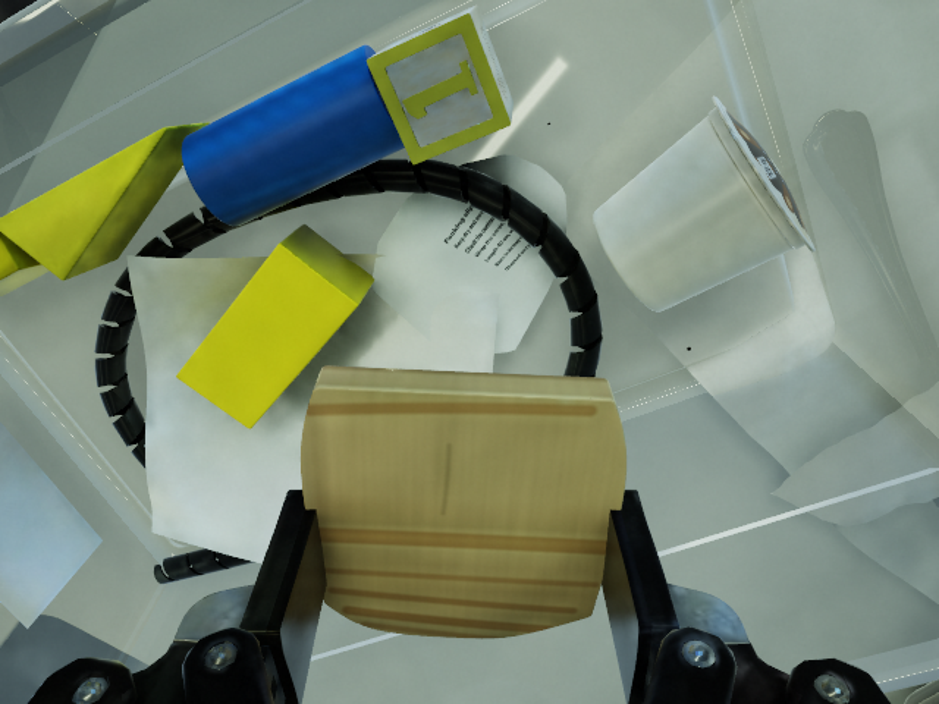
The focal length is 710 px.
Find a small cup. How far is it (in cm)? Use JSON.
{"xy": [690, 189], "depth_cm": 18.5}
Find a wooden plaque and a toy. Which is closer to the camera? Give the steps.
Wooden plaque: at (385, 477), depth ≈ 13.9 cm
Toy: at (420, 78), depth ≈ 18.3 cm
Depths: 13.9 < 18.3
Closer to the camera: wooden plaque
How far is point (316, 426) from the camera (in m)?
0.134
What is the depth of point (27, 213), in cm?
20.8
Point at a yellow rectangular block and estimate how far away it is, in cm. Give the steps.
Location: (235, 373)
Edges: (216, 406), (338, 249)
Size in the image = √((338 − 216)² + (406 − 249)²) = 199 px
Real size ≈ 6.5 cm
Depth = focal length × real size / size in the image = 710 × 6.5 / 199 = 23.2 cm
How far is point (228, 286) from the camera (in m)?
0.239
